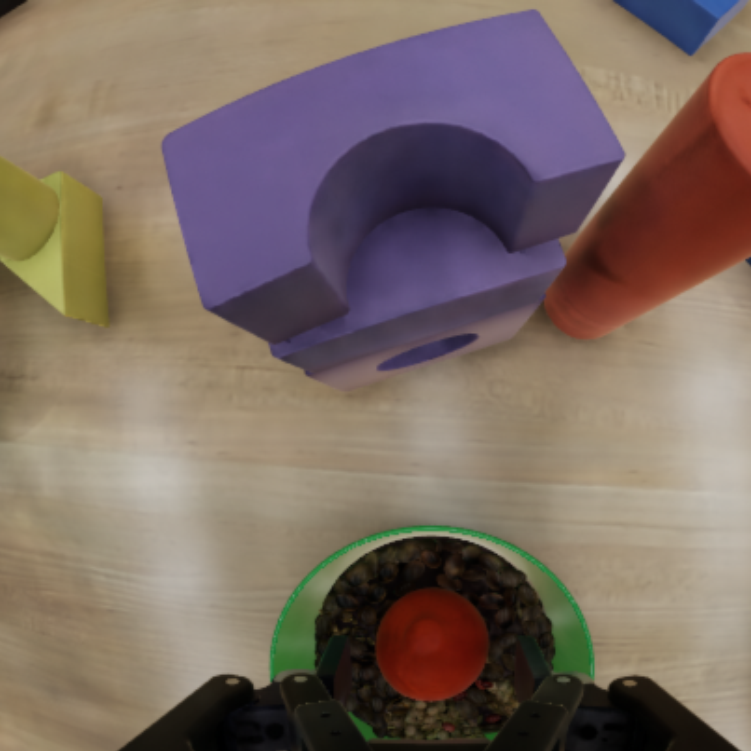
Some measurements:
Input: Should the jaws be shifted right to match up with the surface at (161, 407)?
Output: no
Input: Quick check: fingertips to the surface at (468, 6), along the approach axis, how far?
Output: Counting only the direction the gripper points, the surface at (468, 6) is ahead of the jaw tips by 4 centimeters.
Input: By how much should the gripper move forward to bring its tips level with the surface at (88, 60)?
Output: For the fingertips to be even with the surface at (88, 60), the arm must advance 4 centimeters.
Input: Vertically, in the tool's frame, how far is it from the tool tip's line to the surface at (468, 6)?
Output: In the wrist camera image, the vertical offset of the surface at (468, 6) from the gripper's pointing line is 31 centimeters up.
